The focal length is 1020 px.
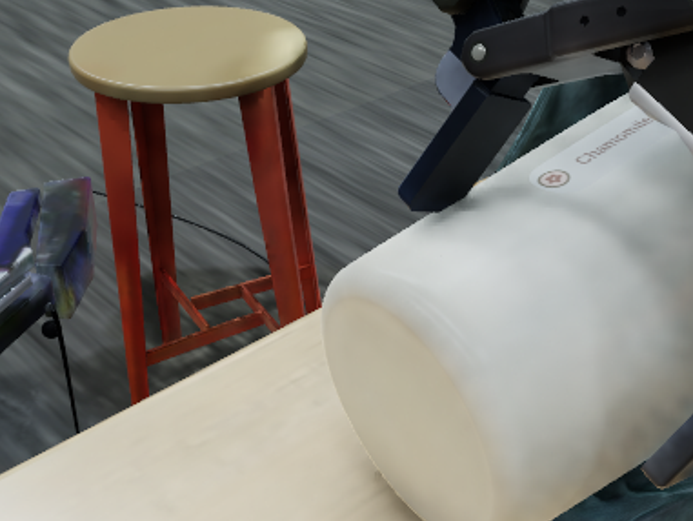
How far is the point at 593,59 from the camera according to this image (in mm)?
228

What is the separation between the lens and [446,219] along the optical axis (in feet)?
0.855

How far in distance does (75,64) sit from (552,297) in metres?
1.316

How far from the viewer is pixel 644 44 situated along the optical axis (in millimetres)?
215

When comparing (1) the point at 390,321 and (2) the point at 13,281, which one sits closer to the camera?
(1) the point at 390,321

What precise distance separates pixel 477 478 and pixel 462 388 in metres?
0.027

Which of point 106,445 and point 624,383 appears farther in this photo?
point 106,445

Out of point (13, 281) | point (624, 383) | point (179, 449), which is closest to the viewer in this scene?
point (624, 383)

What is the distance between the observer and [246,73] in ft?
4.623

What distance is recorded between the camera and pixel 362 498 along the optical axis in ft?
0.966

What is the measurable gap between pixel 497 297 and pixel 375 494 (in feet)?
0.287

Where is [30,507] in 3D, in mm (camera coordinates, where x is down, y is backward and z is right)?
(68, -299, -87)

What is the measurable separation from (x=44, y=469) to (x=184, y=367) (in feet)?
5.363

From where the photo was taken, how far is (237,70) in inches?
55.94

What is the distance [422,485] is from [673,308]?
0.265ft

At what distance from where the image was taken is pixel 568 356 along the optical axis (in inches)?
9.21

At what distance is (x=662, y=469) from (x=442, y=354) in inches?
2.14

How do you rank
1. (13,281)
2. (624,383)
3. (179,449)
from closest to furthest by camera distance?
(624,383)
(179,449)
(13,281)

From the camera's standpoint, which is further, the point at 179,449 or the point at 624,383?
the point at 179,449

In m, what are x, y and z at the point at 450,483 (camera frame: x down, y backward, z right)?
(0.056, -0.256, 0.026)

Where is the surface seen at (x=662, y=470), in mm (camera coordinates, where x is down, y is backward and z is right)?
(45, -214, 68)

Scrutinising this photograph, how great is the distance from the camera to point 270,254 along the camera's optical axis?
5.100ft

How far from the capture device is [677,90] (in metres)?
0.211
